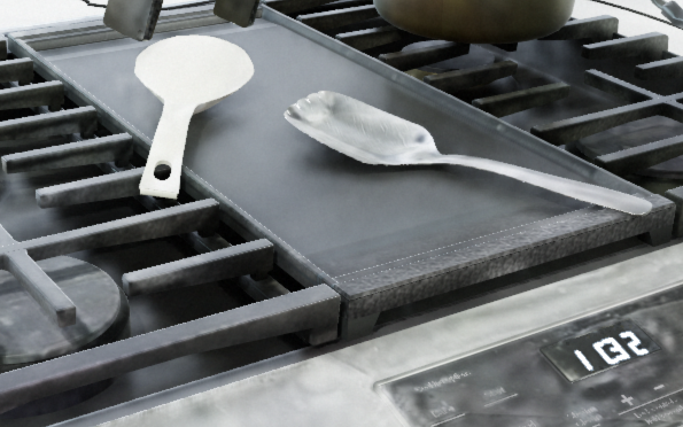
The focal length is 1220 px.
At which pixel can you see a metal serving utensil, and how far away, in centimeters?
(349, 118), 81.4 centimeters

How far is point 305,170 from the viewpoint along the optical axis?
2.490ft

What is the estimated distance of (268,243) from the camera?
0.647 metres

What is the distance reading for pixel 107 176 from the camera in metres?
0.719

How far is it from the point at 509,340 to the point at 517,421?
0.055 meters

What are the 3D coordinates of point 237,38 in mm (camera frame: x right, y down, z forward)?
(-86, -145, 1000)

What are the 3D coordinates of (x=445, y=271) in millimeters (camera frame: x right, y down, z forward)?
(54, 30, 634)

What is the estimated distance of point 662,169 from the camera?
2.775ft

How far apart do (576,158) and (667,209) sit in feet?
0.257

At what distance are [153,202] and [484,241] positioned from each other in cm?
20.6

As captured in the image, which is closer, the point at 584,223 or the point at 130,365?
the point at 130,365

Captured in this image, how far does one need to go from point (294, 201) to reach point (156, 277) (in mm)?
131

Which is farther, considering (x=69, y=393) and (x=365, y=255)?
(x=365, y=255)

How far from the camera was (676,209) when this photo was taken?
0.729m

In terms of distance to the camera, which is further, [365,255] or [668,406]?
[365,255]

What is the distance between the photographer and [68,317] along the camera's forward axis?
578 millimetres

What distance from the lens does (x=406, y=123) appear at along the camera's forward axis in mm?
811

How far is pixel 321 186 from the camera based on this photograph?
738 mm
